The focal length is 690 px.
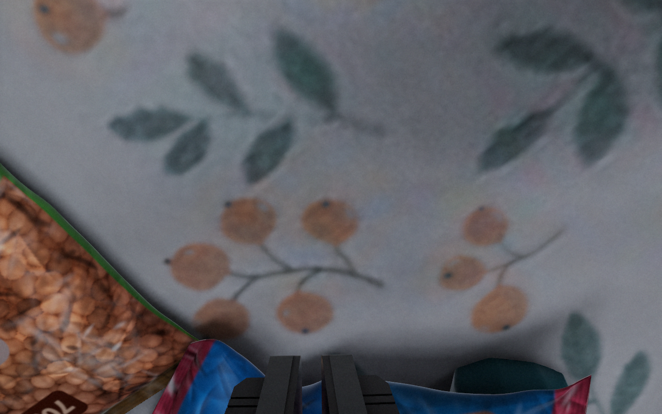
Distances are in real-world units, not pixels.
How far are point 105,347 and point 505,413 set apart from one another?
0.465ft

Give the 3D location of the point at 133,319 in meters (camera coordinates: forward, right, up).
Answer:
(0.249, -0.071, -0.040)

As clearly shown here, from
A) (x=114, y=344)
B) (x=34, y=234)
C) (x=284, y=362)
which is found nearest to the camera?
(x=284, y=362)

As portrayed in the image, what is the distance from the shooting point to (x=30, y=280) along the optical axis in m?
0.229

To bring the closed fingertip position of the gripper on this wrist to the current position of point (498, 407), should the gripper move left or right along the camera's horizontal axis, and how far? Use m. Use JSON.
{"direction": "right", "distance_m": 0.061}

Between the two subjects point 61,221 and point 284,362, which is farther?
point 61,221

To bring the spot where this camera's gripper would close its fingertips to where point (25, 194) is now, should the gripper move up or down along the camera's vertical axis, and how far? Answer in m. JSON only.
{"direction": "up", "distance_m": 0.048}

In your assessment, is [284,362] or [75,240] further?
[75,240]

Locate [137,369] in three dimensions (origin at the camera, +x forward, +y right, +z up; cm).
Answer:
(25.8, -7.2, -6.1)

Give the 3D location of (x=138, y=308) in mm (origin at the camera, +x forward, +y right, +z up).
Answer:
(251, -70, -37)

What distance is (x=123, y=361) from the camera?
0.254m

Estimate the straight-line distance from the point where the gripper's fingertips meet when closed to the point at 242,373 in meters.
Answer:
0.107

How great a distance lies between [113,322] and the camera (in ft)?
0.805

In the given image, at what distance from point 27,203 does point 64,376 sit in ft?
0.219

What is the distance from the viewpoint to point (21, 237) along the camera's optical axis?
22.5cm

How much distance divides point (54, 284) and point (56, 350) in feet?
0.087

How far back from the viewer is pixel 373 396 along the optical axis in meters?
0.140

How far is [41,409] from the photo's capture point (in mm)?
258

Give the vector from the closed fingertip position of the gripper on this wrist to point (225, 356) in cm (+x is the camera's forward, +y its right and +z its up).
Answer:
(10.1, -3.4, -1.0)

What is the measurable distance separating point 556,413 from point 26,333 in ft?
0.596

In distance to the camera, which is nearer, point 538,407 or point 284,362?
point 284,362

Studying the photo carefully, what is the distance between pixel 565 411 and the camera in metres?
0.231

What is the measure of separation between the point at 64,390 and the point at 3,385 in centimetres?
2.1

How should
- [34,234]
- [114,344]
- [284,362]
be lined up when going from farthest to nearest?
[114,344]
[34,234]
[284,362]

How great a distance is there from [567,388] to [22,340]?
185 mm

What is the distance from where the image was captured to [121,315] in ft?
0.809

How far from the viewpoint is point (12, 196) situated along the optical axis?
0.224 metres
